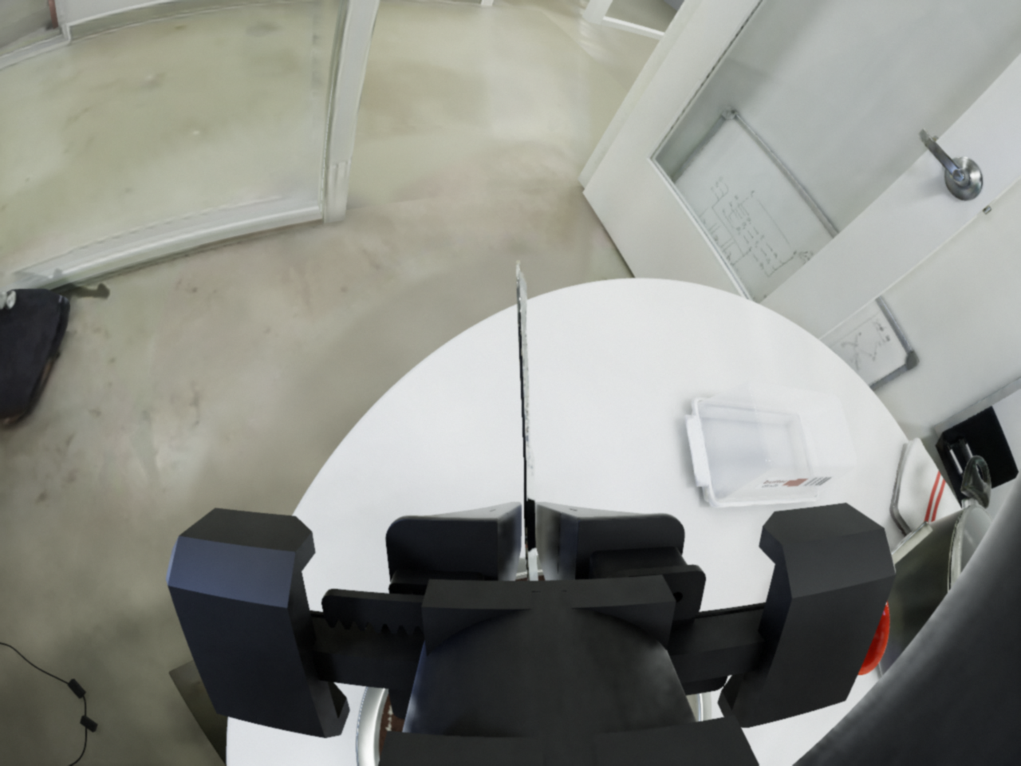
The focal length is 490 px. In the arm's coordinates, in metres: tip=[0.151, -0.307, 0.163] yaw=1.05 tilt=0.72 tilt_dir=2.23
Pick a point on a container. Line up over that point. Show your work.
Container: at (812, 447)
Spot straight below the gripper: (454, 554)
Gap right in the image: about 0.275 m
Gap up in the image: about 0.074 m
Image right, in the arm's axes = (cos(yaw), sin(yaw)) = (cos(1.05), sin(1.05)) = (0.498, 0.867)
Image up, in the arm's axes = (-sin(yaw), cos(yaw)) = (-0.867, 0.498)
Move = gap right * image right + gap up * image up = 0.275 * (0.498, 0.867) + 0.074 * (-0.867, 0.498) = (0.073, 0.275) m
New position = tip + move = (0.151, -0.307) + (0.073, 0.275) = (0.224, -0.032) m
Distance to move = sqrt(0.073^2 + 0.275^2) = 0.285 m
Already lined up (within 0.02 m)? 0.285 >= 0.02, so no
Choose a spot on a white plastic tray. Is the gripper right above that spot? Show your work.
White plastic tray: at (696, 430)
Spot straight below the gripper: (454, 554)
Gap right in the image: about 0.198 m
Gap up in the image: about 0.105 m
Image right, in the arm's axes = (cos(yaw), sin(yaw)) = (cos(1.05), sin(1.05)) = (0.498, 0.867)
Image up, in the arm's axes = (-sin(yaw), cos(yaw)) = (-0.867, 0.498)
Move = gap right * image right + gap up * image up = 0.198 * (0.498, 0.867) + 0.105 * (-0.867, 0.498) = (0.008, 0.224) m
New position = tip + move = (0.151, -0.307) + (0.008, 0.224) = (0.159, -0.083) m
Distance to move = sqrt(0.008^2 + 0.224^2) = 0.224 m
Lined up (within 0.02 m)? 0.224 >= 0.02, so no
